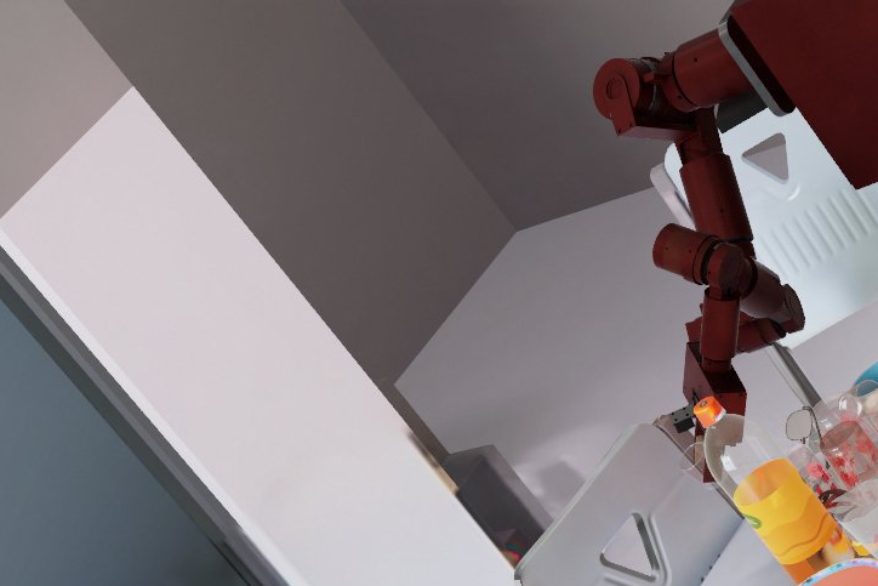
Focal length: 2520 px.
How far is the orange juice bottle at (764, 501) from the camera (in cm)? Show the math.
True span ≈ 8.4 cm
Edge pixels: (744, 516), (800, 475)
Apparent span = √((800 - 744)² + (516 - 475)²) = 69 px
Distance = focal length × true span / apparent span = 2520 × 8.4 / 69 = 306.8 cm
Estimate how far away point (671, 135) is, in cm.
344.6
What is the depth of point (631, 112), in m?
3.372
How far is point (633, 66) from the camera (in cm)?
337.5
